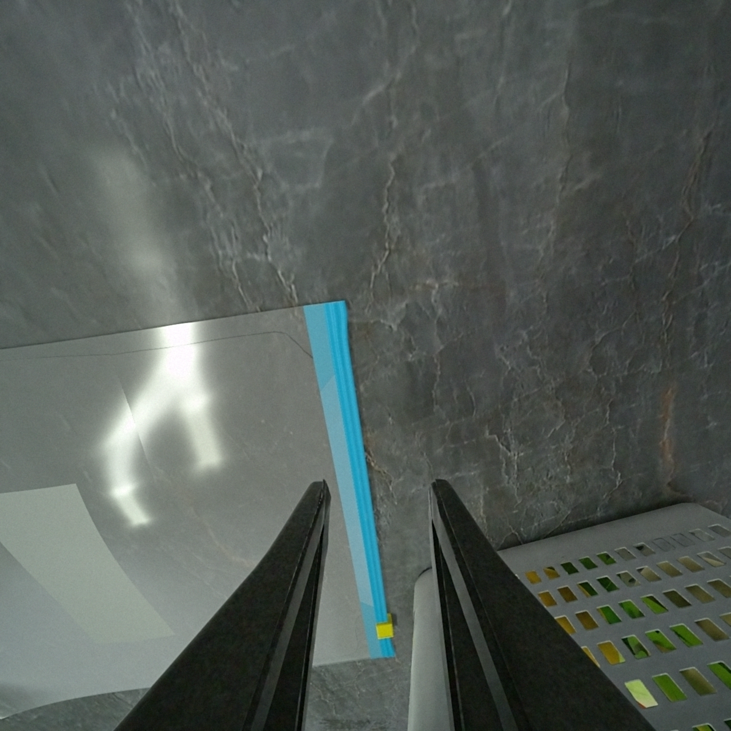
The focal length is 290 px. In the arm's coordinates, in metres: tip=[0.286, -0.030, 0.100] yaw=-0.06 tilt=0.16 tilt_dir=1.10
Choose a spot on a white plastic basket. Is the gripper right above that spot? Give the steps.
White plastic basket: pixel (649, 531)
Going straight down, the gripper lands at: (366, 409)
Offset right in the picture ~ 0.163 m
Offset up in the picture ~ -0.078 m
Picture right, in the arm's axes = (cos(yaw), sin(yaw)) = (cos(-0.06), sin(-0.06)) = (0.998, -0.060)
Picture up, in the arm's axes = (-sin(yaw), cos(yaw)) = (0.060, 0.998)
Move = offset right * picture right + offset up * picture up = 0.163 * (0.998, -0.060) + (-0.078) * (0.060, 0.998) = (0.158, -0.088) m
Target = tip + move = (0.286, -0.030) + (0.158, -0.088) = (0.444, -0.118) m
Length of the move = sqrt(0.158**2 + (-0.088)**2) = 0.181 m
Lined up (within 0.02 m)? 0.181 >= 0.02, so no
